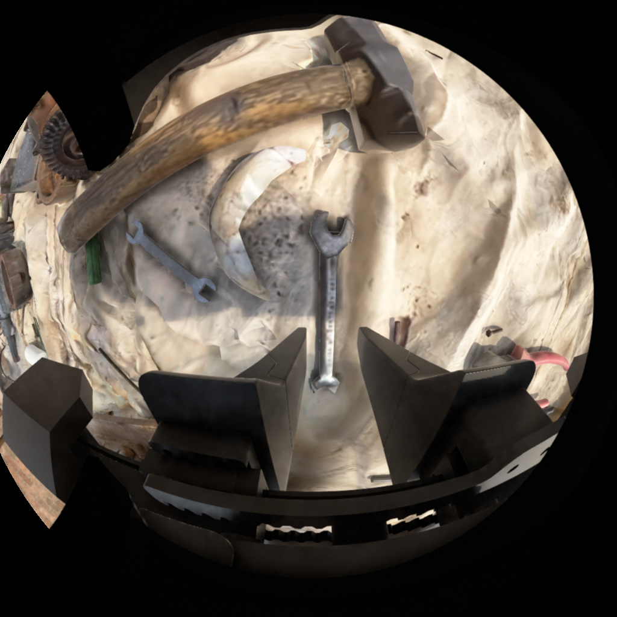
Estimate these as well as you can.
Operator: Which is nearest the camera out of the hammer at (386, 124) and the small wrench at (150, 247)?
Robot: I'd say the hammer.
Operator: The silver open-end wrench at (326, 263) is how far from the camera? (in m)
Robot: I'd estimate 0.140 m.
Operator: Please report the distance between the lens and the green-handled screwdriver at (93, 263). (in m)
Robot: Estimated at 0.142 m.
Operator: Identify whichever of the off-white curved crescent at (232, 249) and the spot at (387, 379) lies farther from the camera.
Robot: The off-white curved crescent at (232, 249) is more distant.
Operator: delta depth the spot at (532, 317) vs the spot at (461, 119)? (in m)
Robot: by 0.042 m
